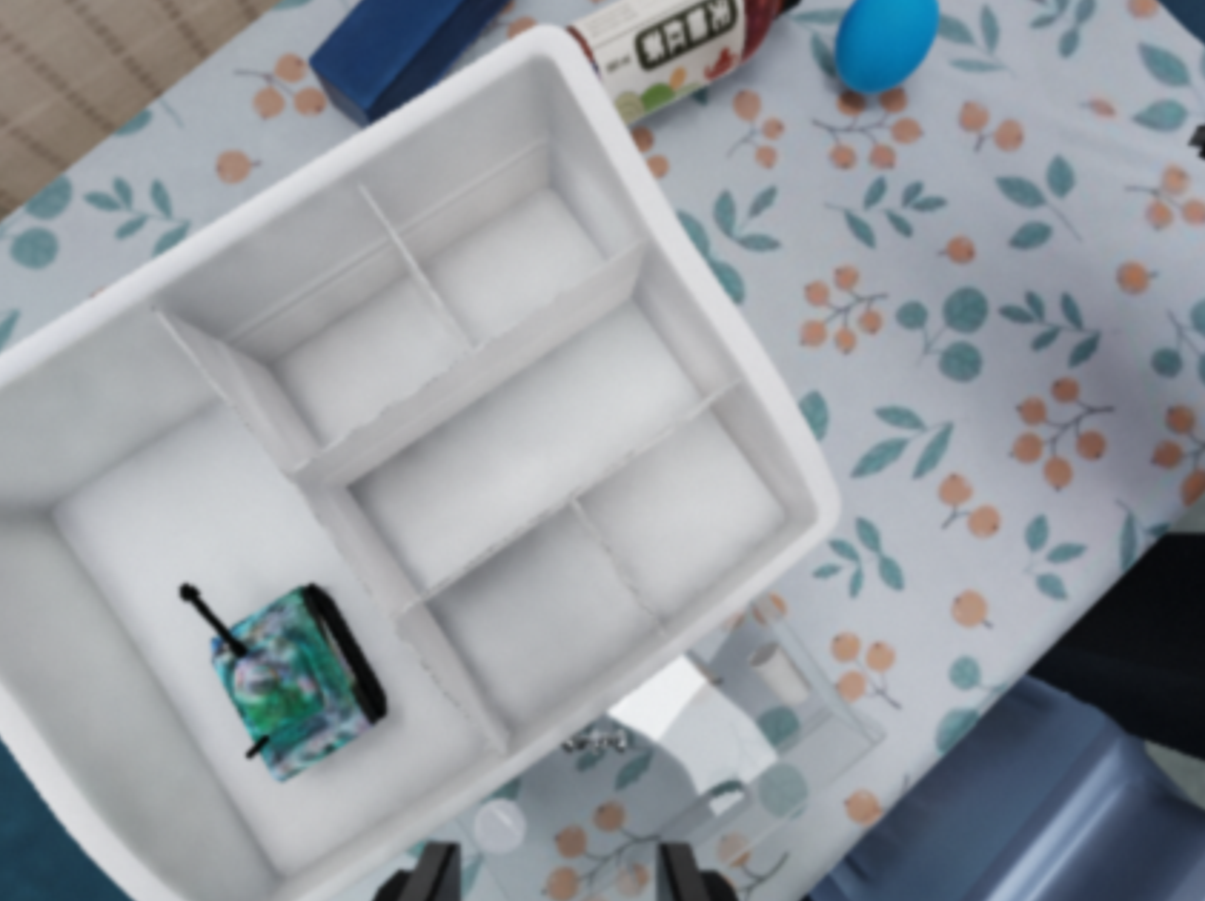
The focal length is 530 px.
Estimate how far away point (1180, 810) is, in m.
0.378
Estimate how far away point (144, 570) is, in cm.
17.3
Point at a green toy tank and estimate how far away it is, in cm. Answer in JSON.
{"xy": [310, 647], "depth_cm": 15.7}
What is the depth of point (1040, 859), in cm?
40.4
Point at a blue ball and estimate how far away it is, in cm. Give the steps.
Location: (871, 32)
Edges: (854, 0), (919, 65)
Apparent size = sqrt((919 - 854)**2 + (65 - 0)**2) = 92 px
Physical size ~ 6.1 cm
Depth = focal length * physical size / apparent size = 530 * 6.1 / 92 = 35.1 cm
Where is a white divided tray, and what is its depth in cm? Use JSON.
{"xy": [616, 284], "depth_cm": 16.3}
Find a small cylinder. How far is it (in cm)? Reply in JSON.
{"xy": [779, 670], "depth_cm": 27.2}
